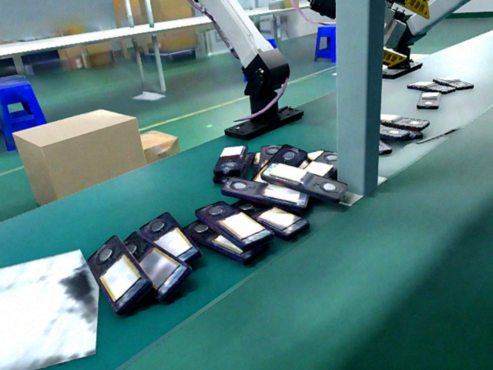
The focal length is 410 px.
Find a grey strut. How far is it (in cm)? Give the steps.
Location: (353, 149)
Endpoints: (336, 102), (381, 102)
Span in pixels = 381 - 336 = 45 px
Actual span ≈ 5.7 cm
Distance from the camera = focal length · actual span / span in pixels = 410 · 5.7 / 45 = 51.9 cm
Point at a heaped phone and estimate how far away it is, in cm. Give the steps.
Location: (277, 197)
Endpoints: (224, 184), (307, 202)
Span in pixels = √((307 - 224)² + (202 - 184)²) = 85 px
Actual span ≈ 11.9 cm
Distance from the camera = focal length · actual span / span in pixels = 410 · 11.9 / 85 = 57.4 cm
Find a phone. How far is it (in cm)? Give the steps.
Location: (112, 277)
Endpoints: (101, 288), (137, 260)
Span in pixels = √((137 - 101)² + (288 - 260)²) = 46 px
Actual span ≈ 4.8 cm
Distance from the camera = focal length · actual span / span in pixels = 410 · 4.8 / 46 = 42.8 cm
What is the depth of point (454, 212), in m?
0.527
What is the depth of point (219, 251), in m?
0.485
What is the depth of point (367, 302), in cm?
39.6
